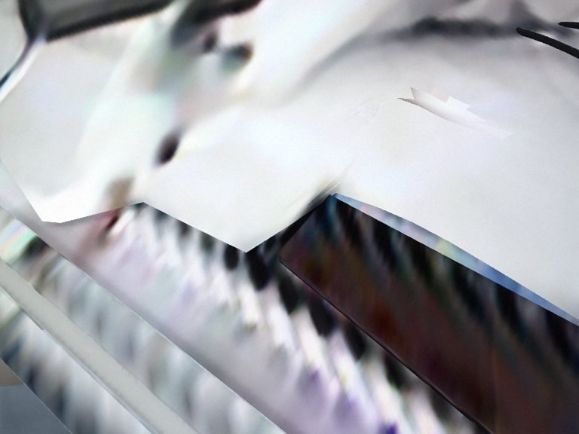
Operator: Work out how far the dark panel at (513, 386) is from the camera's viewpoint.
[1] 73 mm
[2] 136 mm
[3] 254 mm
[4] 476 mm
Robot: [2] 136 mm
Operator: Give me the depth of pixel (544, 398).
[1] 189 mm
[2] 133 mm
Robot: [2] 133 mm
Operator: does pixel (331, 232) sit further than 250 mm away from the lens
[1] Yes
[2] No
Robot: [2] No
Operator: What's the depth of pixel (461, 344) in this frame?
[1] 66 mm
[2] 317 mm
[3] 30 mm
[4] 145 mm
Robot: [4] 145 mm
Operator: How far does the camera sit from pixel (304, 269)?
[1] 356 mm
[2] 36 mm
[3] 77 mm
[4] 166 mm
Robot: [4] 166 mm
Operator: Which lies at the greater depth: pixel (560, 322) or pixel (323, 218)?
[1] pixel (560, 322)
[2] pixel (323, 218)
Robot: [2] pixel (323, 218)
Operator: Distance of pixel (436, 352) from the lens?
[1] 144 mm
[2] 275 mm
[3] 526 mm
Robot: [1] 144 mm
